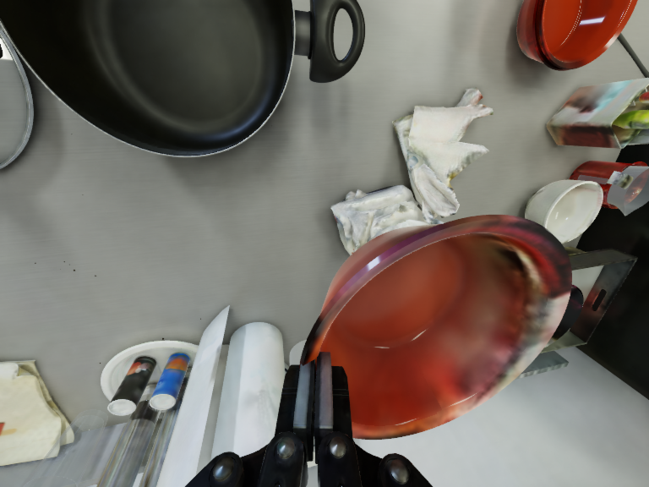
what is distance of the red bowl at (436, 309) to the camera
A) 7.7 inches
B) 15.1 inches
A
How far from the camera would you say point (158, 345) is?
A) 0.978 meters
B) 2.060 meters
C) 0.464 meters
C
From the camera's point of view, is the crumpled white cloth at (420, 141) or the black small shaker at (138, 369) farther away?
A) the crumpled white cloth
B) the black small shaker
B
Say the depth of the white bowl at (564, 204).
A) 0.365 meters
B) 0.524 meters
B
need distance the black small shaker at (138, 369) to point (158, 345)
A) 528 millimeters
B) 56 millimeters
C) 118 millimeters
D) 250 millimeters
B
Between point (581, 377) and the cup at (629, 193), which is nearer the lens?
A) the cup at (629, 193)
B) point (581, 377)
A
